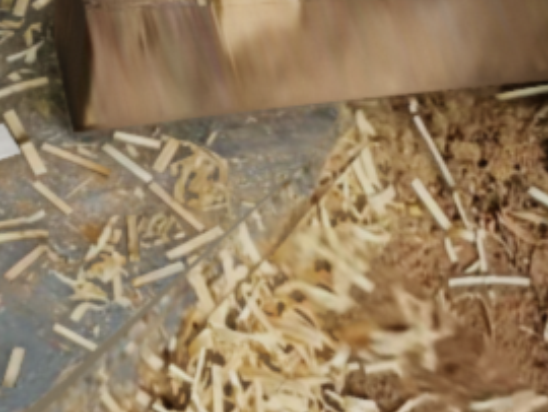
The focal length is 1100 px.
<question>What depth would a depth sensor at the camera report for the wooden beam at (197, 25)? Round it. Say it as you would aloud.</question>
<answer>sixty-two centimetres</answer>
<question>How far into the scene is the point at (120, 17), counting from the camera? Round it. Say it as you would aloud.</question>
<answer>sixty centimetres</answer>
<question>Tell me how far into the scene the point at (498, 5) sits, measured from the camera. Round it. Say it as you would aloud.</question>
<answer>sixty-nine centimetres</answer>
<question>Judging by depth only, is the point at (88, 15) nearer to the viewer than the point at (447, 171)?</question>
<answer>yes</answer>
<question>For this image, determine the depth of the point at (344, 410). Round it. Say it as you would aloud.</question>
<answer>sixty-eight centimetres</answer>
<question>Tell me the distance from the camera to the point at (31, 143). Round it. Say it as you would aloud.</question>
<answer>sixty-seven centimetres</answer>
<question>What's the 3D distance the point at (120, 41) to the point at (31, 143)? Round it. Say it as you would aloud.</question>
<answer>nine centimetres</answer>
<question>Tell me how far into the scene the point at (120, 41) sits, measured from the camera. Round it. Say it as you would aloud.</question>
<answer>sixty-two centimetres</answer>
